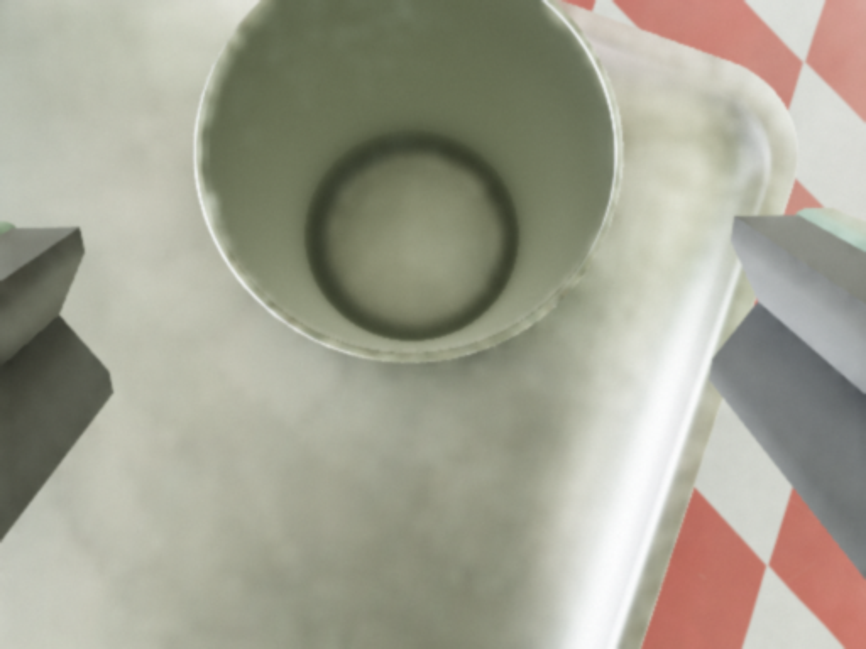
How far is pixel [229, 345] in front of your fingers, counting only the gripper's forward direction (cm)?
Roughly 7.7 cm.

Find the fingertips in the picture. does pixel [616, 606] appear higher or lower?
Lower.

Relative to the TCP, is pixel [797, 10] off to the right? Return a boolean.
True

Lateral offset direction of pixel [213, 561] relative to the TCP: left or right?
Left.

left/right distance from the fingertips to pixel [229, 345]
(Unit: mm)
47 mm left.

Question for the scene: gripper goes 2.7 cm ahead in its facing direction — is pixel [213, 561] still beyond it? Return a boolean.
True

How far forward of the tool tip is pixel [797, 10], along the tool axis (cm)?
Roughly 23.5 cm.

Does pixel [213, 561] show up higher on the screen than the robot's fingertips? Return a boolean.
False.

